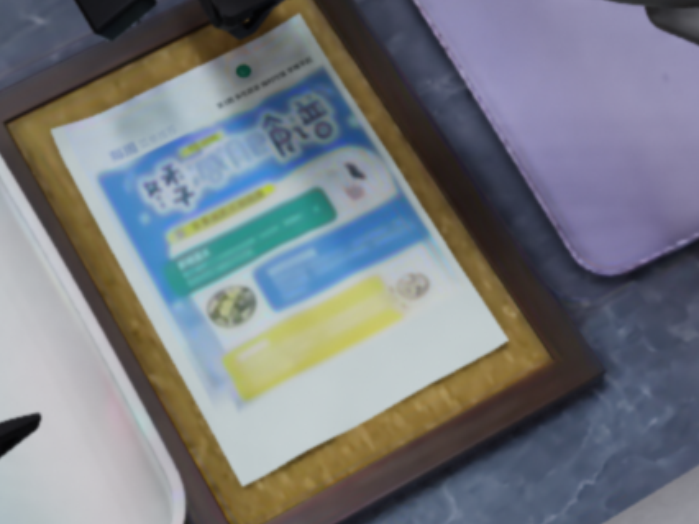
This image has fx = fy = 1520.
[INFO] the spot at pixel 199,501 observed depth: 100.2 cm.
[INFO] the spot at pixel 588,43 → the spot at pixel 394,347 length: 29.2 cm.
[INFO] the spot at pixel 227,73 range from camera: 112.6 cm.
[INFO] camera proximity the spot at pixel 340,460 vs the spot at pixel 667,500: The spot at pixel 667,500.
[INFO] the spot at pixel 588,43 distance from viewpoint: 115.9 cm.
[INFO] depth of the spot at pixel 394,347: 105.1 cm.
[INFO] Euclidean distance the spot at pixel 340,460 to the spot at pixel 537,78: 33.4 cm.
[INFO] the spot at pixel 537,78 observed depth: 114.7 cm.
